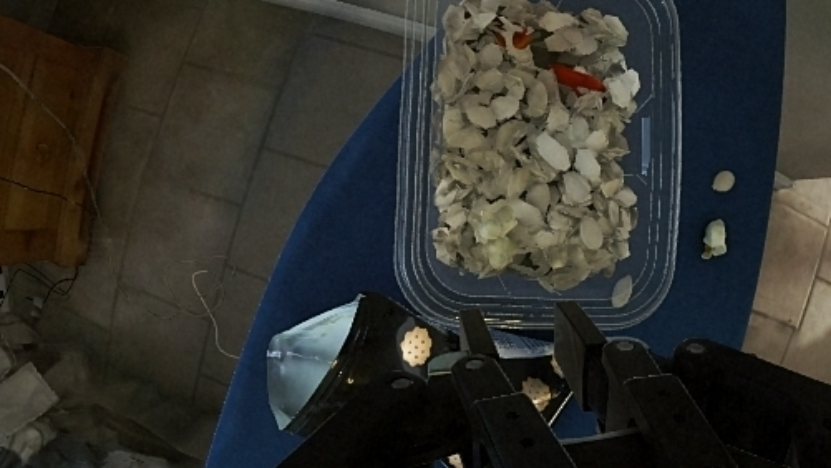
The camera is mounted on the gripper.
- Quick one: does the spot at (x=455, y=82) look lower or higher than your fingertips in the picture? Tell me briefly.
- The spot at (x=455, y=82) is higher in the picture.
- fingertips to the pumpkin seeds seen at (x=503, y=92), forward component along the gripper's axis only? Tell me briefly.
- Looks like 0.116 m.
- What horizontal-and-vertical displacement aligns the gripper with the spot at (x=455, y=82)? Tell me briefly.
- Approximately 0.014 m left and 0.088 m up.
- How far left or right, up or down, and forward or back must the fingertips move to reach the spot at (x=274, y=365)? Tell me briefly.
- Roughly 0.111 m left, 0.057 m down and 0.085 m forward.
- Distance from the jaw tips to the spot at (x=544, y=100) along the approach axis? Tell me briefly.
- Roughly 0.107 m.
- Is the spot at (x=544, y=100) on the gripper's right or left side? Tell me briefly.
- Confirmed: right.
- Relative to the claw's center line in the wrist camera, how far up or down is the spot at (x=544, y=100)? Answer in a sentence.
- You need 0.080 m up.
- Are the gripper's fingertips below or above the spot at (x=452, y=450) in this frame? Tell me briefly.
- In the frame, the gripper's fingertips are above the spot at (x=452, y=450).
